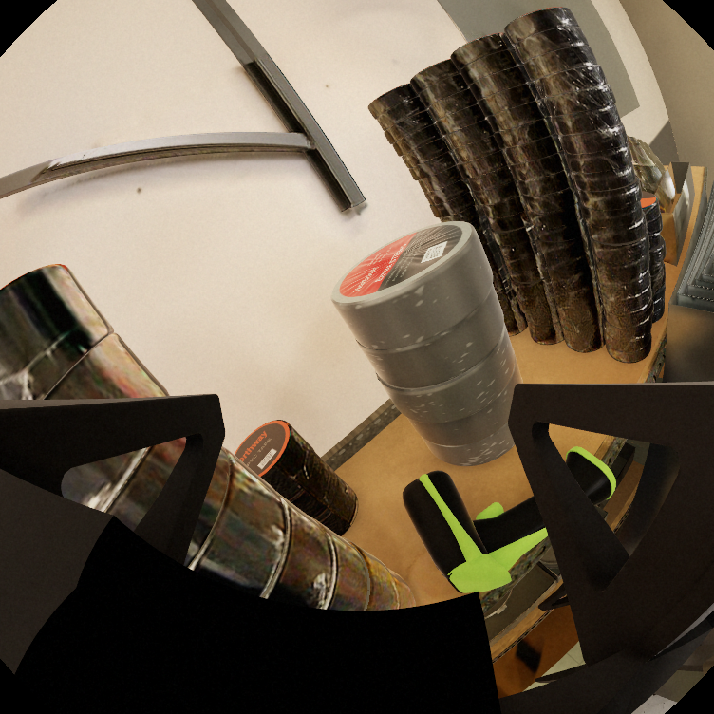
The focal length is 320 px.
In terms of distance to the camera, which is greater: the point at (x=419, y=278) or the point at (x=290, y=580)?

The point at (x=419, y=278).

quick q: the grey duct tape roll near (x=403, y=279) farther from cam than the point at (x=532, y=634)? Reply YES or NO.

NO.

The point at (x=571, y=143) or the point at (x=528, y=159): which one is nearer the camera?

The point at (x=571, y=143).

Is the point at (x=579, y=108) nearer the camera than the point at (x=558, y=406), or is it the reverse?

The point at (x=558, y=406).

